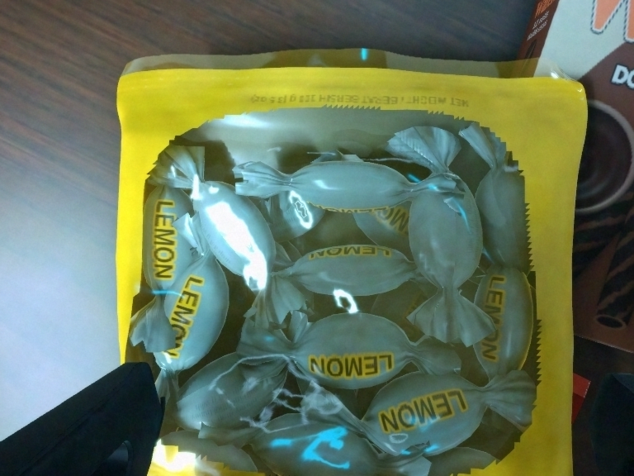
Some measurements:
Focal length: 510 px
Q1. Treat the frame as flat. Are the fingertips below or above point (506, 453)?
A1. In the frame, the fingertips are above point (506, 453).

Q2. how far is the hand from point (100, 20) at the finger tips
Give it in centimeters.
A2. My estimate: 13.2 centimeters.

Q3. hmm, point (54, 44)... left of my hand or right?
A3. Going by the photo, left.

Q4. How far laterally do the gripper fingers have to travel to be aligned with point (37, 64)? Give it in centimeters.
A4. 10.0 centimeters left or so.

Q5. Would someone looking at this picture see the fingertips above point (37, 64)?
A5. No.

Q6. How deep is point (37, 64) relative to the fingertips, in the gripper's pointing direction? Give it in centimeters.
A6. Something like 8.6 centimeters.

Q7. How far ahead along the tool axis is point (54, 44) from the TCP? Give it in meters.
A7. 0.089 meters from the fingertips.

